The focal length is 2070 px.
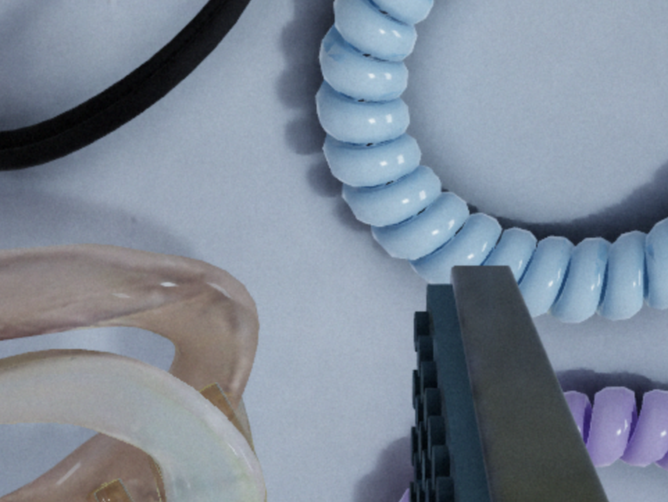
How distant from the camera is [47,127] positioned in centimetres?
21.3

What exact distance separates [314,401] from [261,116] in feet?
0.121

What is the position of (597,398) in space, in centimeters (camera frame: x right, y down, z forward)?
(3.0, 1.7, 23.9)

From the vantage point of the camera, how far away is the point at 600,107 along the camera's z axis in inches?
9.04

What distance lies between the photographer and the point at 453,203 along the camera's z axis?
0.748 ft

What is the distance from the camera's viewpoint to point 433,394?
15.2 cm

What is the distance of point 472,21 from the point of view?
226mm

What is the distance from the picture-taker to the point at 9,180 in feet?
0.772

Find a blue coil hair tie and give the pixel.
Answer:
(586, 278)

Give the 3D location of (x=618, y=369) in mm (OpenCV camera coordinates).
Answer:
(33, 14, 244)

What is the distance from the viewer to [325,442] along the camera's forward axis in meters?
0.249

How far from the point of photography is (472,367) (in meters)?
0.150

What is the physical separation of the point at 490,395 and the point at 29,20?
9.8cm
